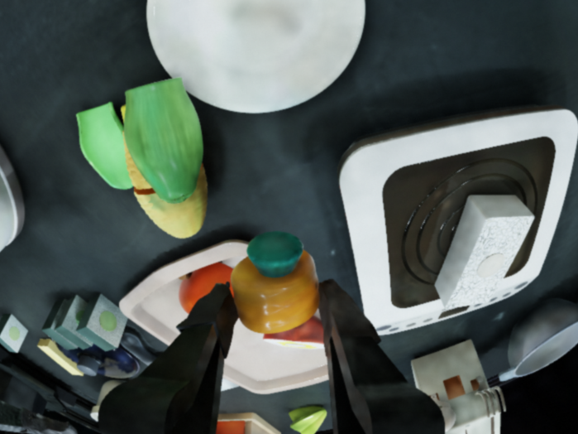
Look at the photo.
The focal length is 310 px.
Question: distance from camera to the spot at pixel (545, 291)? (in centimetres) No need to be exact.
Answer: 27 cm, roughly.

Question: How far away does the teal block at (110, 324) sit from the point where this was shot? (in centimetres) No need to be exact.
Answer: The depth is 23 cm.

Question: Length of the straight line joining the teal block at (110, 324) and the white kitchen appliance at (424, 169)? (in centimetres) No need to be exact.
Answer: Roughly 27 cm in a straight line.

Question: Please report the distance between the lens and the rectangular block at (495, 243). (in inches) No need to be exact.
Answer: Roughly 6 in from the viewpoint.

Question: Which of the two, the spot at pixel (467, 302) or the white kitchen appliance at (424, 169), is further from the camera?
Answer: The spot at pixel (467, 302) is farther.

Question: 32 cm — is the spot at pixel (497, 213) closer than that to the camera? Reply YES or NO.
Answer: YES.

